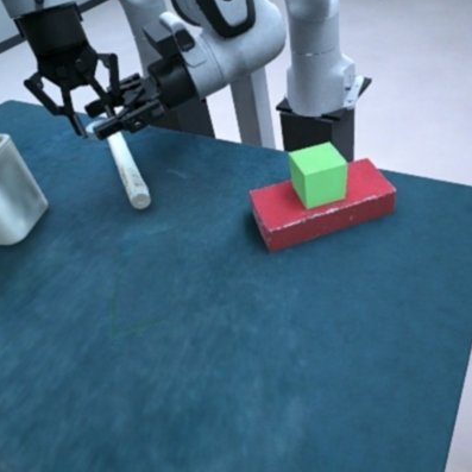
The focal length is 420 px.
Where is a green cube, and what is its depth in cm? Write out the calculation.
Pixel: (314, 163)
Edges: (312, 146), (328, 203)
Size in the image = sqrt((328 - 312)**2 + (203 - 146)**2) = 59 px
Actual size ~ 9.7 cm
Distance = focal length * actual size / size in the image = 420 * 9.7 / 59 = 69.1 cm
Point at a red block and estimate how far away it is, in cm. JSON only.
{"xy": [363, 186], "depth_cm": 71.2}
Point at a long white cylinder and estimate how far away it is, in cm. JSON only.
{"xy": [136, 189], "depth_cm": 81.1}
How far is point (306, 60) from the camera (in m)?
0.908
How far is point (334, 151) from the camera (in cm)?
67.3
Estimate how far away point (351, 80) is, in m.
1.030
